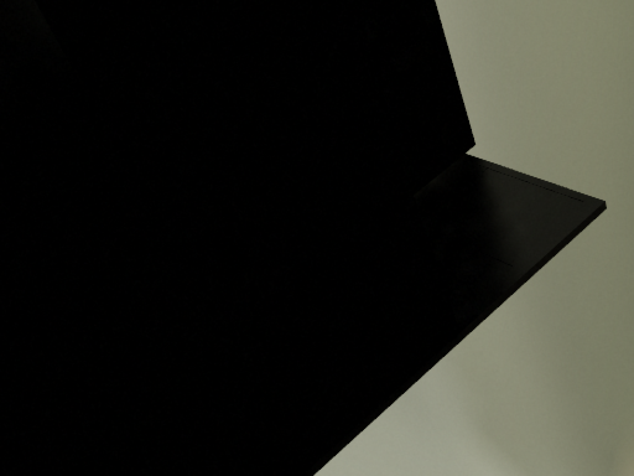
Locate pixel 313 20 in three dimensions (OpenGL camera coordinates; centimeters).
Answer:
(-1.2, 85.0, -365.0)

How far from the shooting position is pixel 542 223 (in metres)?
5.246

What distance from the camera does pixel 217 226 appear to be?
368.1 centimetres

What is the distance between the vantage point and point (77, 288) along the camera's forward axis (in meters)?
3.395

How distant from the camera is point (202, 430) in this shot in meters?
3.968

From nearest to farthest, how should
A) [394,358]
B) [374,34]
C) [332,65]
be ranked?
[332,65], [394,358], [374,34]

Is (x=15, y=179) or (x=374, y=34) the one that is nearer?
(x=15, y=179)

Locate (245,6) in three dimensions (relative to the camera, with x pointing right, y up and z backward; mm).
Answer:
(-263, 854, -3448)

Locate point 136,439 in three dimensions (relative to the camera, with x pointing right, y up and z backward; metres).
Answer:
(-0.729, -0.814, -3.773)

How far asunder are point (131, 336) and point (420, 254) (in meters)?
1.500

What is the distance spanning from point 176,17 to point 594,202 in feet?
9.472

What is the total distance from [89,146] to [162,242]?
49.5cm

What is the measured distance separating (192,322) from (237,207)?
19.67 inches

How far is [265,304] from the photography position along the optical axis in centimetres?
395.8

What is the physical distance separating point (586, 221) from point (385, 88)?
1.370 metres

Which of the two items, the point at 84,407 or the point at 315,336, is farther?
the point at 315,336

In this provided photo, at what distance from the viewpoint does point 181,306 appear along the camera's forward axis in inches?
145.64

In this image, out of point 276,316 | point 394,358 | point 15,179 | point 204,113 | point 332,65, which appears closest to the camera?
point 15,179

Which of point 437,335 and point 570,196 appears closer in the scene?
point 437,335

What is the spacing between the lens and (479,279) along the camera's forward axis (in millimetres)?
5066

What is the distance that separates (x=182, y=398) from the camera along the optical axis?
3.848 m

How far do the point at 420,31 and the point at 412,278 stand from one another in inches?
68.37

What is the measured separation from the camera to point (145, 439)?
3.799 meters
